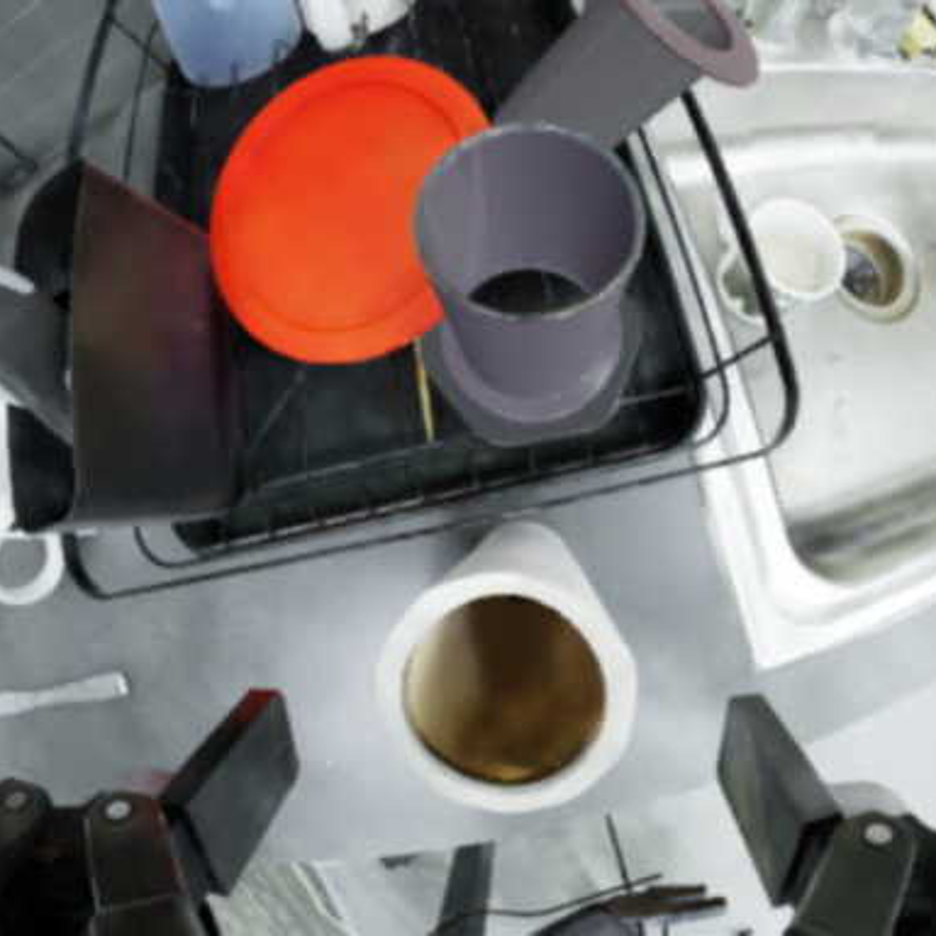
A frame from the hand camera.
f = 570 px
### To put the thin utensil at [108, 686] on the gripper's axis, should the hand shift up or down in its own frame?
down

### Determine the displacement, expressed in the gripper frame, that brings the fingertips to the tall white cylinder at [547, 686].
right 0.009 metres, then down 0.020 metres, then forward 0.042 metres

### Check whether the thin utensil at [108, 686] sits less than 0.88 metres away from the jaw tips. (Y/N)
Y

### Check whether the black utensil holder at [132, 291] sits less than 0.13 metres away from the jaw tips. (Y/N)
N

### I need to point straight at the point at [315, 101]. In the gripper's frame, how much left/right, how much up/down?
left 0.107 metres, then up 0.212 metres

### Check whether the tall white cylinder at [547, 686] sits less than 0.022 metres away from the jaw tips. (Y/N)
N

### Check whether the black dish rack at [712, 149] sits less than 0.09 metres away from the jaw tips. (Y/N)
N

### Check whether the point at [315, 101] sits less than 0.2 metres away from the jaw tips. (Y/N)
N

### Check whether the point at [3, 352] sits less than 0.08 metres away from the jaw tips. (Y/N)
N

